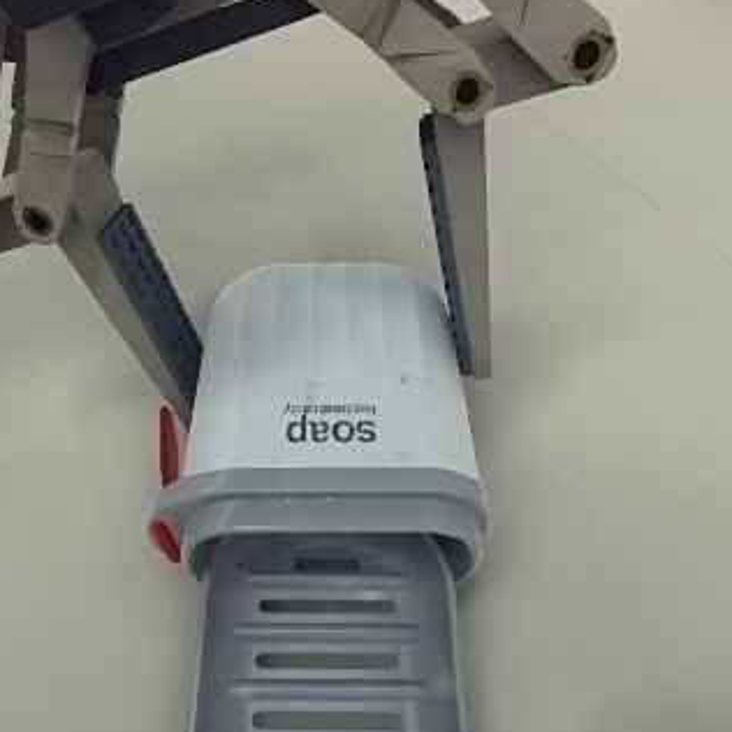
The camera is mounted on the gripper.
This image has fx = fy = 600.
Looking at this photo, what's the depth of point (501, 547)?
About 15.4cm.
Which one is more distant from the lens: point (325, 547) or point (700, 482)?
It's point (700, 482).
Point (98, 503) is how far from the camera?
It's about 15.4cm away.
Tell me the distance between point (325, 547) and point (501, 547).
Around 4.7cm, point to point.
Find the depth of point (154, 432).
Its depth is about 17.1cm.
